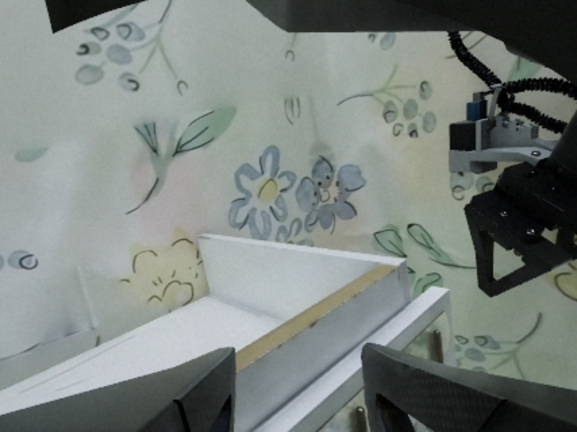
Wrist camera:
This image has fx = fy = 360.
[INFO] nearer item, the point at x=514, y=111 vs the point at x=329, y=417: the point at x=329, y=417
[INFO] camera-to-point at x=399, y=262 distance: 21.9 centimetres
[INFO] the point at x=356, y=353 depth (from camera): 18.4 centimetres
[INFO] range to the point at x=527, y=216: 25.7 centimetres
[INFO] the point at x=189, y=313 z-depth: 36.3 centimetres
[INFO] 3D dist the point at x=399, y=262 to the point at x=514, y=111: 18.8 centimetres
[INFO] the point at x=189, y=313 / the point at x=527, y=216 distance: 30.2 centimetres
